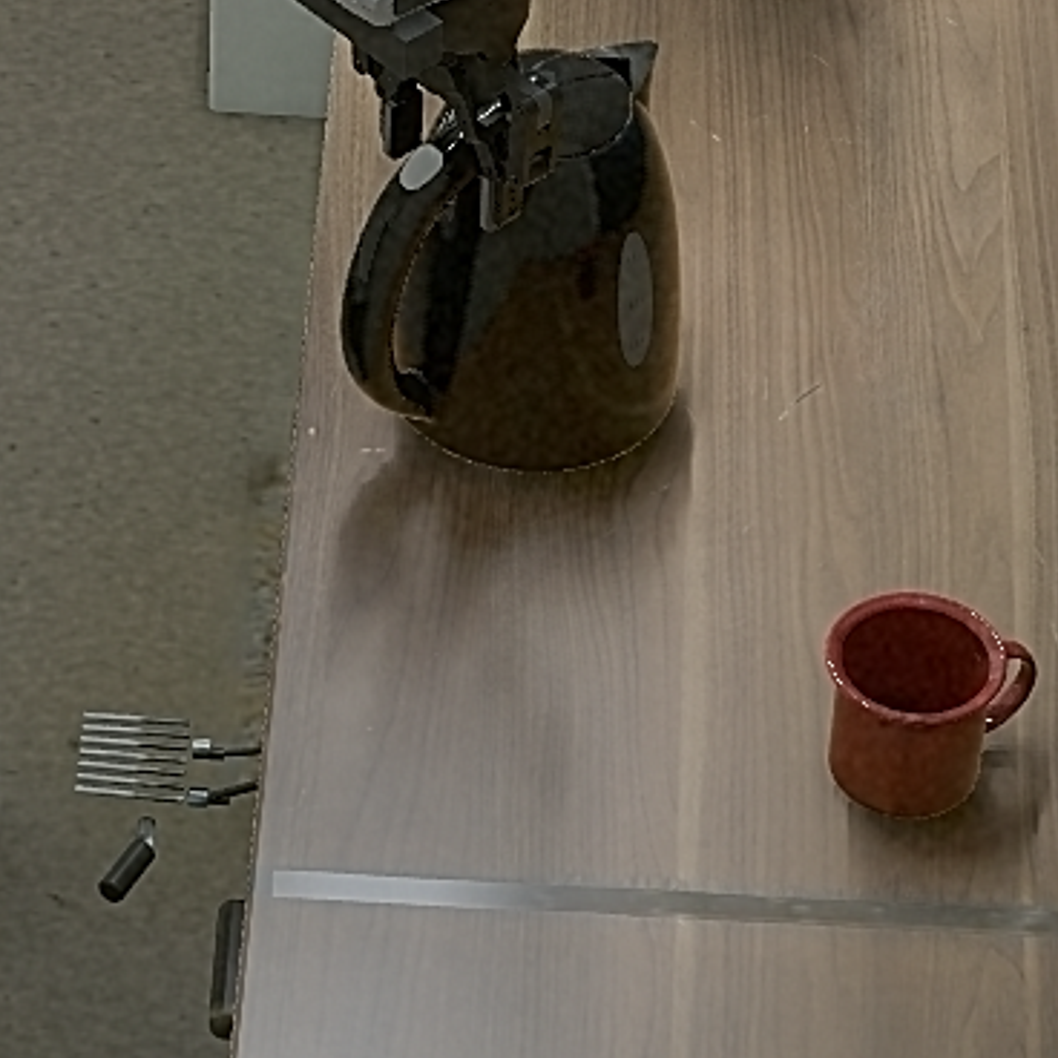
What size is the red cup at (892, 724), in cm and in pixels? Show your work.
True size: about 11.4 cm
Edge pixels: (848, 797), (963, 607)
Size in pixels = sqrt((963 - 848)^2 + (797 - 607)^2) = 222 px
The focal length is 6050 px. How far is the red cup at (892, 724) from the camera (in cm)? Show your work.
Distance from the camera = focal length * true size / size in pixels = 6050 * 11.4 / 222 = 310.7 cm
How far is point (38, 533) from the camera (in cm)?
446.8
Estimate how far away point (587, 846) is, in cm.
306.1
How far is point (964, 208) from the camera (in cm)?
345.7
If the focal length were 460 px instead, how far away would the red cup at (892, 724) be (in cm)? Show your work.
Distance from the camera = focal length * true size / size in pixels = 460 * 11.4 / 222 = 23.6 cm
